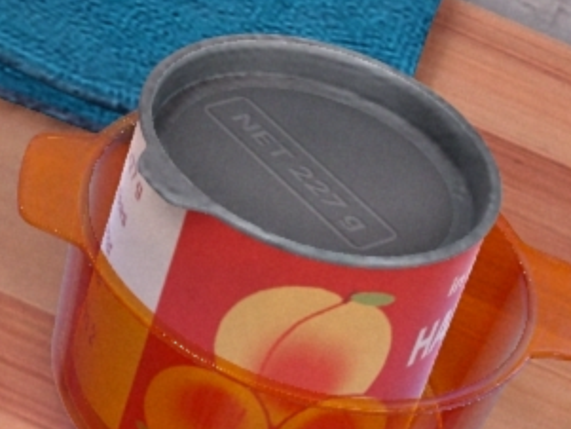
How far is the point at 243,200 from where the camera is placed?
18.33 inches

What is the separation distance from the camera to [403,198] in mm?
479

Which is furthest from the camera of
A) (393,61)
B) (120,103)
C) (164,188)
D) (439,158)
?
(393,61)

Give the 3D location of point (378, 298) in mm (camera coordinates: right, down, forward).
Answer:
(16, 14, 455)

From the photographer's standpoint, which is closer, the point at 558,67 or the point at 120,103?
the point at 120,103

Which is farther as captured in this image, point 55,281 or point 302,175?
point 55,281

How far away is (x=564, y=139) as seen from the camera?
60.7cm

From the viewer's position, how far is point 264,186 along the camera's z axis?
0.470 meters

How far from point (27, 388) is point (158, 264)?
0.145 feet

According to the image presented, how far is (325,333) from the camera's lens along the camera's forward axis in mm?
457

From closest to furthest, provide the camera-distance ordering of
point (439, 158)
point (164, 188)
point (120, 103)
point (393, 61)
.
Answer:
point (164, 188), point (439, 158), point (120, 103), point (393, 61)

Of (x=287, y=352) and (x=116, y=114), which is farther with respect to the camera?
(x=116, y=114)

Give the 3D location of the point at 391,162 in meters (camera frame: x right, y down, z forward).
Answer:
(0.019, -0.009, 0.487)

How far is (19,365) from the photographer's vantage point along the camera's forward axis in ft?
1.625

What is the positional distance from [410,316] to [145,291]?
1.80 inches

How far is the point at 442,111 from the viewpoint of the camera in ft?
1.618

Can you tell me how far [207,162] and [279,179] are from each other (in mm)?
13

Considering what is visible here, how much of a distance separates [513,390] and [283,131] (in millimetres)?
79

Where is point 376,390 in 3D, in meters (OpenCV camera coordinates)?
(0.016, 0.030, 0.471)

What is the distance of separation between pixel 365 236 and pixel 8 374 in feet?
0.240

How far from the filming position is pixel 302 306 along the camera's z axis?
45.4cm

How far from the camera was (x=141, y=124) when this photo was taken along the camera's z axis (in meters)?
0.463

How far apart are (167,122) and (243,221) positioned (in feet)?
0.123
